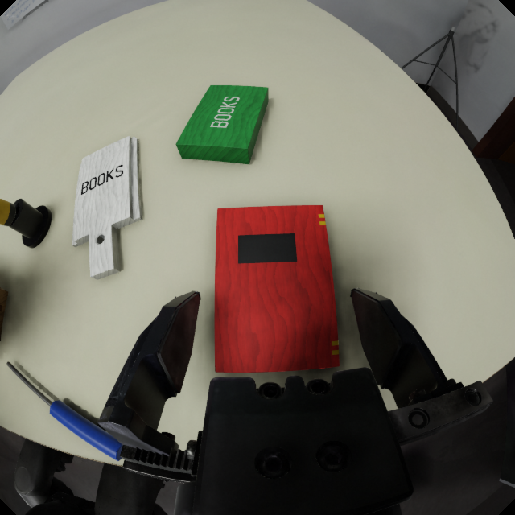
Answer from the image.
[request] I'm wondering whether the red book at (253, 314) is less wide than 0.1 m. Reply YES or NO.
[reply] YES.
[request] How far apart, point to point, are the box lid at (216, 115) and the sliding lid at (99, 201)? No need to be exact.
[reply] Straight line: 0.12 m.
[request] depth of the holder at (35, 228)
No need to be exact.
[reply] Maybe 0.16 m.
